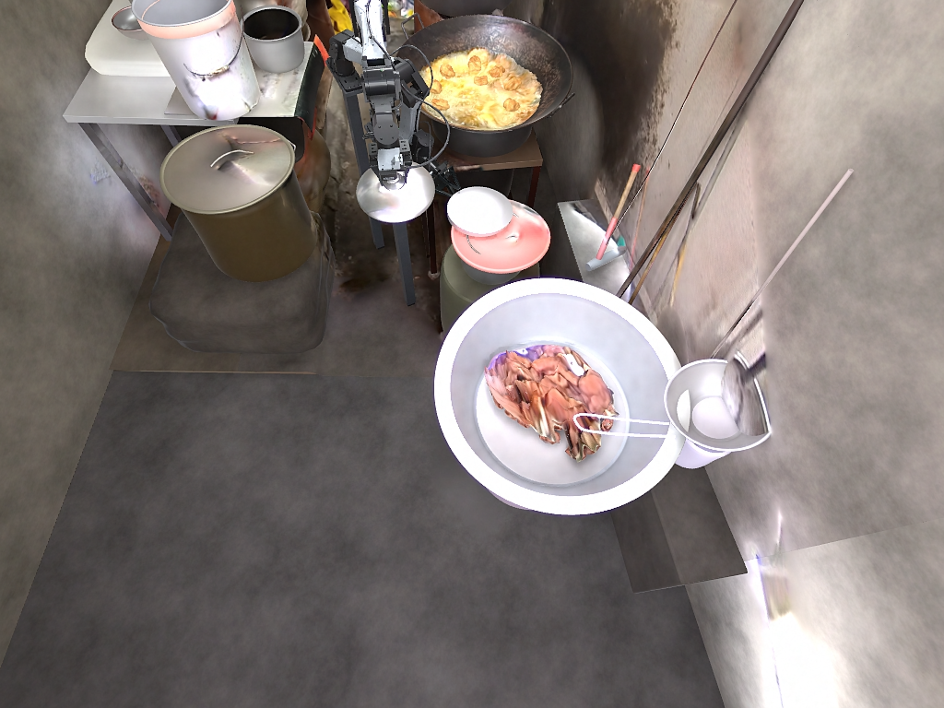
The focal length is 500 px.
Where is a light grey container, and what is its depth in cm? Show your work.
Location: (716, 436)
Endpoints: (683, 366), (735, 451)
Size in the image = √((735 - 683)² + (451 - 366)²) = 100 px
Real size ≈ 27.3 cm
Distance from the camera = focal length × real size / size in the image = 500 × 27.3 / 100 = 136.5 cm
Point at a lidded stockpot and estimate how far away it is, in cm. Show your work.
Location: (246, 168)
Endpoints: (159, 182), (294, 155)
Size in the image = √((294 - 159)² + (182 - 155)²) = 138 px
Real size ≈ 45.6 cm
Distance from the camera = focal length × real size / size in the image = 500 × 45.6 / 138 = 165.2 cm
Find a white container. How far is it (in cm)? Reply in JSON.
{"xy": [217, 64], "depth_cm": 169.5}
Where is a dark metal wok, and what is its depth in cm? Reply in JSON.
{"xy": [536, 90], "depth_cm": 194.5}
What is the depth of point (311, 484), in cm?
198.6
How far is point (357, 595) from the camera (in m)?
1.804
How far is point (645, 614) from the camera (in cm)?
180.2
